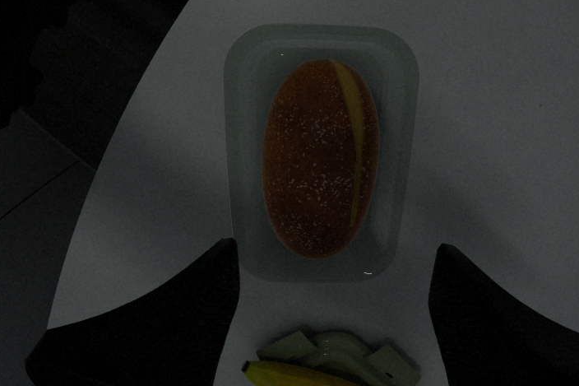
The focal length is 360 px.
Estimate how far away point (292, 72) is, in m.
0.179
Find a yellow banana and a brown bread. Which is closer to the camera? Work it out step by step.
Yellow banana: at (275, 376), depth ≈ 25.1 cm
Brown bread: at (301, 165), depth ≈ 17.2 cm
Depths: 17.2 < 25.1
Closer: brown bread
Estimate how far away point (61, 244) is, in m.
0.669
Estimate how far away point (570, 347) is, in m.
0.052
